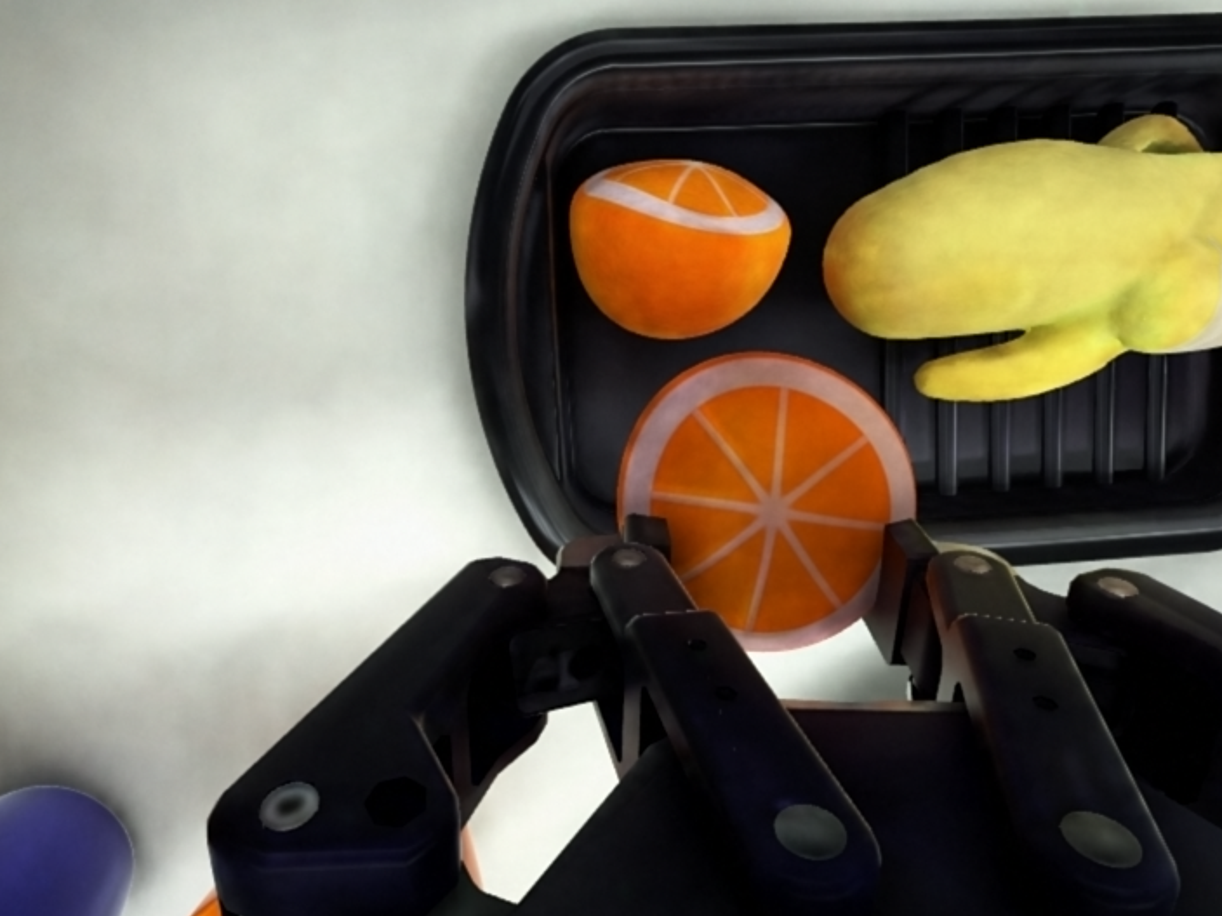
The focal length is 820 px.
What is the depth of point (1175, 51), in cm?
22.4
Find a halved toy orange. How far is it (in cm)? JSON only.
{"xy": [765, 435], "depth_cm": 14.1}
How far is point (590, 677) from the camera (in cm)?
12.4
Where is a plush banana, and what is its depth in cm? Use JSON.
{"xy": [1200, 254], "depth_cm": 19.3}
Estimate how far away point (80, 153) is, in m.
0.234
